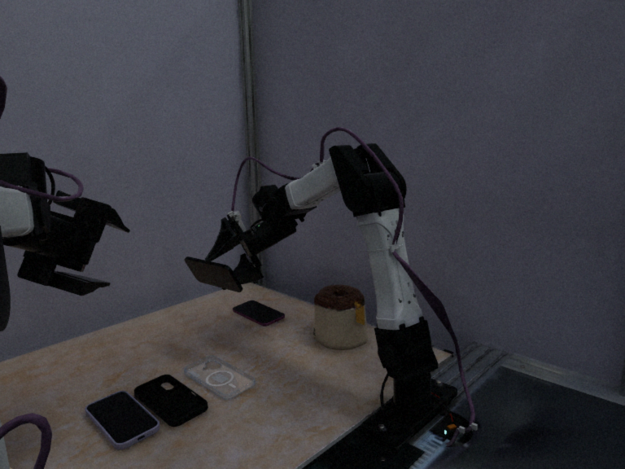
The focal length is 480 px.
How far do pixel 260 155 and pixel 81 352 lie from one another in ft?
2.412

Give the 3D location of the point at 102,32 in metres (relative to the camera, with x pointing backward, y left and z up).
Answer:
(-1.115, 0.489, 0.470)

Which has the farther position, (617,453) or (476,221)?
(476,221)

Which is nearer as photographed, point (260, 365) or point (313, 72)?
point (260, 365)

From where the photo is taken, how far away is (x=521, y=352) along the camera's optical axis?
1008mm

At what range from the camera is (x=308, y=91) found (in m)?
1.283

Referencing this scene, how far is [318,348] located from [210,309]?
0.370 metres

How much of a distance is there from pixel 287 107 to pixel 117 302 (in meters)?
0.700

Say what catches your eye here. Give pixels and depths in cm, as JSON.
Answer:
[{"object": "lilac phone case", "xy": [132, 442], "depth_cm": 75.8}, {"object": "black phone case", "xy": [172, 403], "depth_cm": 86.6}, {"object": "dark flat slab", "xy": [223, 280], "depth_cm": 98.2}, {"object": "brown-topped cream cylinder", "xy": [335, 309], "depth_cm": 102.7}, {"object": "clear phone case", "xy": [229, 383], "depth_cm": 92.8}]

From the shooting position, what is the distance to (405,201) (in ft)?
3.727

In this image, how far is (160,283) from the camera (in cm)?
132.8

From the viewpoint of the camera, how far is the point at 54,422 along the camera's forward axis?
826 millimetres

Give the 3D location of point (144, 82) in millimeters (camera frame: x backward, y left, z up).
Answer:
(-1204, 423, 382)

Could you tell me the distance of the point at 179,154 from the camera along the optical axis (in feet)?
4.282

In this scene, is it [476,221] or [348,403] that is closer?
[348,403]

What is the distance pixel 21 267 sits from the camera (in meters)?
0.719

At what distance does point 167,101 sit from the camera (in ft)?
4.119

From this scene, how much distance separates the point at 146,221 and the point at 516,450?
0.993m
